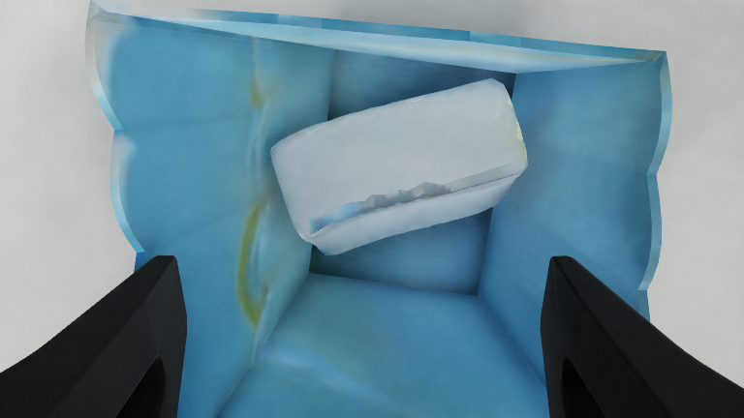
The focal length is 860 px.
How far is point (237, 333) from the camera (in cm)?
16.7
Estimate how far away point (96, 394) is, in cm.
9.0
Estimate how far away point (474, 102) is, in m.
0.163
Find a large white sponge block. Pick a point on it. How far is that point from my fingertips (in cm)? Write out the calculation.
Where the fingertips would meet: pixel (363, 288), depth: about 12.7 cm
Large white sponge block: pixel (326, 173), depth: about 16.0 cm
Forward = object depth - fingertip depth = 16.0 - 12.7 = 3.3 cm
Right of the fingertips: about -0.7 cm
Down from the fingertips: about -1.8 cm
Total distance = sqrt(forward^2 + right^2 + down^2) = sqrt(3.3^2 + (-0.7)^2 + (-1.8)^2) = 3.8 cm
